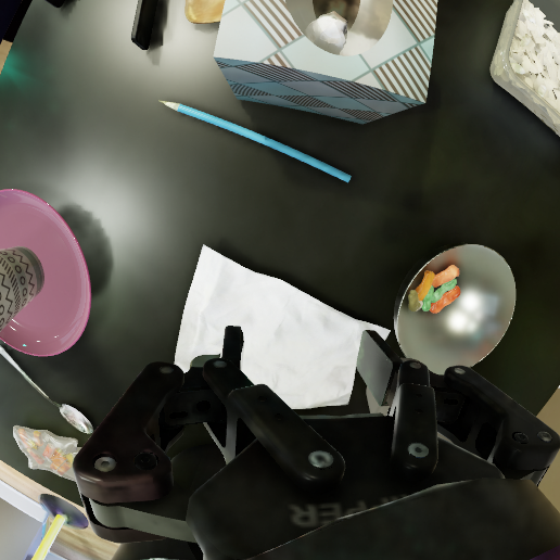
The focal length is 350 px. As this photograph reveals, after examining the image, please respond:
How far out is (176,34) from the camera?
0.807 feet

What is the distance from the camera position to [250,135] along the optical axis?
272mm

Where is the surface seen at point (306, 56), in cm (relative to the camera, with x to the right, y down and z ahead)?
(1.5, -10.7, 14.7)

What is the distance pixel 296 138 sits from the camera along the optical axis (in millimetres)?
281

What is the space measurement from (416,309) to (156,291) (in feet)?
0.81

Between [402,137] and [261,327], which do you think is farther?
[261,327]

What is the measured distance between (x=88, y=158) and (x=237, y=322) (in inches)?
8.23

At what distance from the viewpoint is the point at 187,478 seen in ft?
1.06

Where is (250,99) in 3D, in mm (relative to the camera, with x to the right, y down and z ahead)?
(-22, -147, 260)

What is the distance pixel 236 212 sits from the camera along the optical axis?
0.987 feet

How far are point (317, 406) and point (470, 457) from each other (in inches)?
11.77

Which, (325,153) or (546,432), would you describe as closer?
(546,432)

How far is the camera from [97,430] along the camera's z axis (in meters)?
0.08

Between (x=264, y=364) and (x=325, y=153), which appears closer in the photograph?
(x=325, y=153)

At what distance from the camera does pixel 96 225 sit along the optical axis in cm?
30.0

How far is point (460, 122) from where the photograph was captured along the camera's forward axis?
0.28m

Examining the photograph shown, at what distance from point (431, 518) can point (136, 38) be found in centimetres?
31.7

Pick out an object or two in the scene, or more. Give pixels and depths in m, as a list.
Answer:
- silver metal spoon (83,424): 0.377 m
- clear packet (52,455): 0.373 m
- small silver metal bowl (481,322): 0.310 m
- purple plate (58,258): 0.308 m
